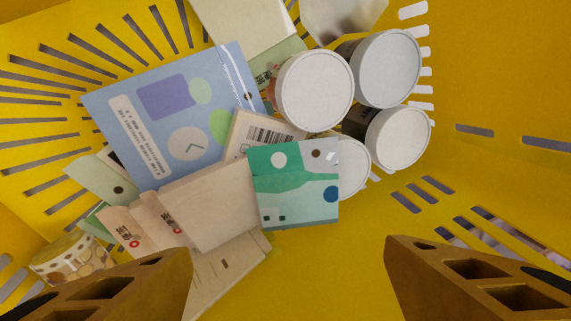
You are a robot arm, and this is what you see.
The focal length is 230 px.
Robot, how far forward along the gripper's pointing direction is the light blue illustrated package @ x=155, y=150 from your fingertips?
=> Roughly 8.8 cm ahead of the tips.
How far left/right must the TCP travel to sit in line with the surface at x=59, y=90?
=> 15.4 cm to the left to line up with the surface at x=59, y=90.
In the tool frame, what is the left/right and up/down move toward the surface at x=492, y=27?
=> The sideways and vertical offset from the gripper's axis to the surface at x=492, y=27 is 12.9 cm to the right and 8.4 cm up.
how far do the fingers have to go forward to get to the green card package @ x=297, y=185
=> Approximately 7.9 cm.
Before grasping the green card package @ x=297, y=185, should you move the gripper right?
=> yes
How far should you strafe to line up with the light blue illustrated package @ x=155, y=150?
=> Estimate: 8.9 cm to the left.
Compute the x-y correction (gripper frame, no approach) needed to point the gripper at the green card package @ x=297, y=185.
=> Aligning the claw with the green card package @ x=297, y=185 in the end effector's frame takes 1.1 cm to the right and 1.8 cm down.
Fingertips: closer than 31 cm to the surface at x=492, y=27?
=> yes
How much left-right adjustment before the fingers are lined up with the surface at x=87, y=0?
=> From here, 12.3 cm to the left.
